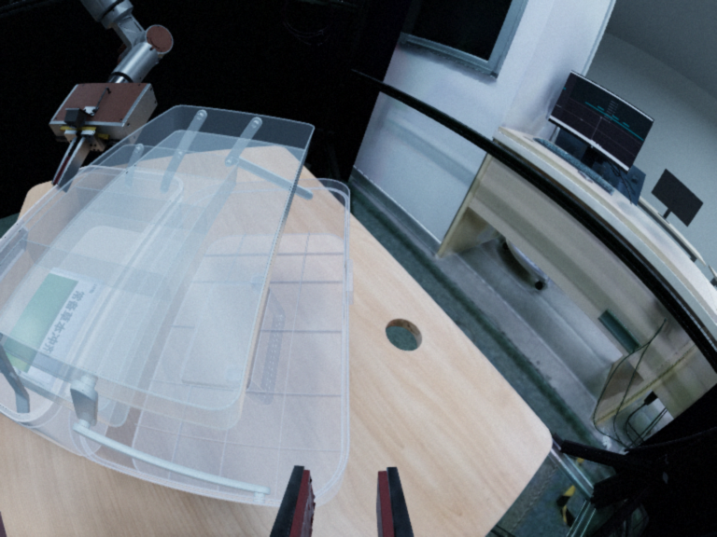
<question>camera distance: the clear plastic storage box at pixel (152, 328) less than point (614, 342)? Answer in JSON.</question>
<answer>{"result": true}</answer>
<question>Checking: how far is point (196, 86) from my camera right now (centimeters)? Answer in JSON.</question>
<answer>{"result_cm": 124.7}</answer>
<question>Can you estimate how far the clear plastic storage box at pixel (152, 328) is from point (177, 82) (centimeters)? Answer in JSON.</question>
<answer>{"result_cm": 161.9}</answer>
<question>how far point (323, 125) from point (560, 428)
In centimeters, please. Answer in JSON.</question>
<answer>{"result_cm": 178.6}</answer>
<question>Verify: point (560, 428) has smaller depth from the camera than point (187, 496). Answer in JSON.</question>
<answer>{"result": false}</answer>
<question>If I'm looking through this camera, how far away is point (297, 3) (centimeters)? Answer in JSON.</question>
<answer>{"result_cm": 122.4}</answer>
